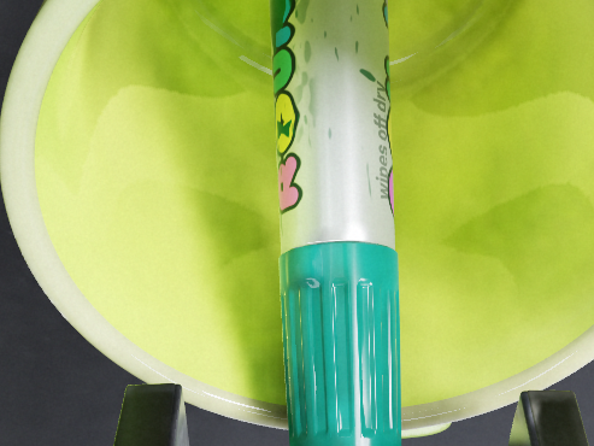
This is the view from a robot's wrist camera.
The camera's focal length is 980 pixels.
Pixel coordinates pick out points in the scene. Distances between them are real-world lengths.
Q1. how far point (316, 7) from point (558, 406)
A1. They're about 65 mm apart.

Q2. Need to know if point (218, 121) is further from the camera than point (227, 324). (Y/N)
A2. Y.

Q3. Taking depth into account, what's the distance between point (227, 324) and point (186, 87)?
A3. Somewhere around 55 mm.

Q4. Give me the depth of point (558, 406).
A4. Estimated at 123 mm.

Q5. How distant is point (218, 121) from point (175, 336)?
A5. Roughly 57 mm.

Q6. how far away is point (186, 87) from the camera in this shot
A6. It's 186 mm away.

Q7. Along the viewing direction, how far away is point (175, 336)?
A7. 143 mm or so.

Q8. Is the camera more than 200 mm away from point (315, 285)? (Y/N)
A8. N.

